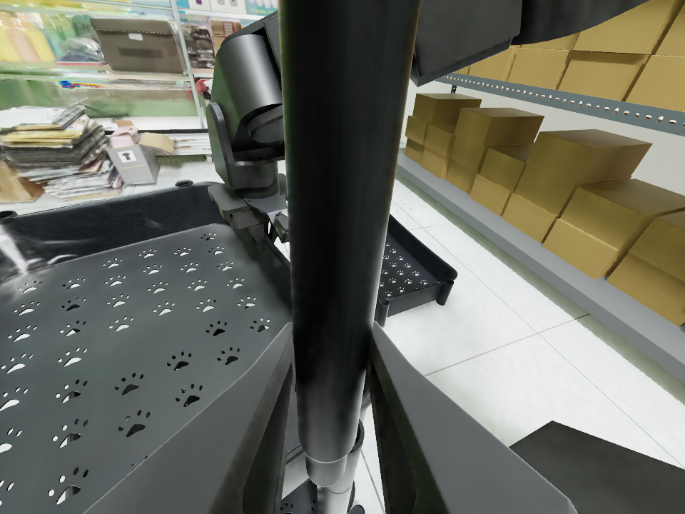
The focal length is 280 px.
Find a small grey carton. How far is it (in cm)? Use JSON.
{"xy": [128, 153], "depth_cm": 132.4}
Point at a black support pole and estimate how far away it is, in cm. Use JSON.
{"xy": [369, 71], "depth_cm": 5.2}
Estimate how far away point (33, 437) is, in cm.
25.5
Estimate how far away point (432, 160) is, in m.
1.52
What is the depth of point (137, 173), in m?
1.38
